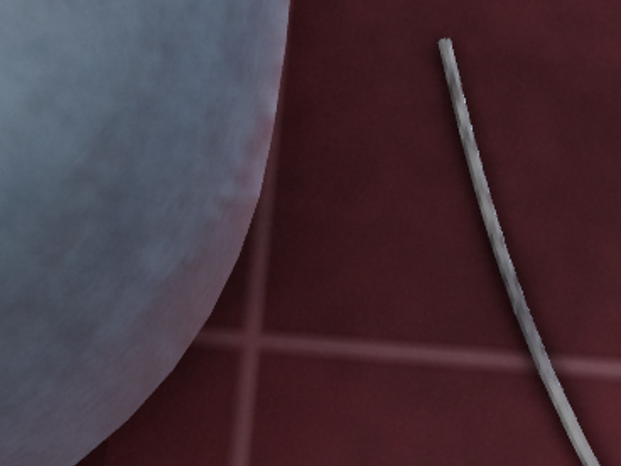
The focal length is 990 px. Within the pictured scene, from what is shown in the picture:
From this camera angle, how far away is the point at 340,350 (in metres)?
0.448

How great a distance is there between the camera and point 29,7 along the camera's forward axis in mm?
224

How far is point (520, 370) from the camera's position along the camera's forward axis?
44.7cm

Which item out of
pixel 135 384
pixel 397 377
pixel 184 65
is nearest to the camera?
pixel 184 65

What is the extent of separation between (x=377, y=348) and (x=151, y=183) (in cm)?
21.6

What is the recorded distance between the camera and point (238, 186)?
1.076 feet

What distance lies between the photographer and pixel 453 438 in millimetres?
433

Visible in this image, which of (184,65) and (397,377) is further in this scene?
(397,377)

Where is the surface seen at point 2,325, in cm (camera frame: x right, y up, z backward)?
(-7.4, -2.2, -23.7)

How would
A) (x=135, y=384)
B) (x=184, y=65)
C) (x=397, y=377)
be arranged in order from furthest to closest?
(x=397, y=377)
(x=135, y=384)
(x=184, y=65)

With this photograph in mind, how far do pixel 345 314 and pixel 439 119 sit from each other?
116 mm

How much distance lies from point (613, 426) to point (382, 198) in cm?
15.1

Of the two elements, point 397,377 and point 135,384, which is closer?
point 135,384

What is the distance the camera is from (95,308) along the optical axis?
26.2 cm

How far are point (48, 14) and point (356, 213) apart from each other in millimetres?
266

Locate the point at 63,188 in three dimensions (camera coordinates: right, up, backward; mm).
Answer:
(-58, 10, -231)

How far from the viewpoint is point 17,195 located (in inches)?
8.82

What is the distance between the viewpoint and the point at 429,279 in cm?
46.4

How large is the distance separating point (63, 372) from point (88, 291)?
0.033 m

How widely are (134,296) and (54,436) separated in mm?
68

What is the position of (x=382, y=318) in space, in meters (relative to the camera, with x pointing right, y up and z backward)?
(0.033, -0.040, -0.455)

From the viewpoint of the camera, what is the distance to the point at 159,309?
306mm
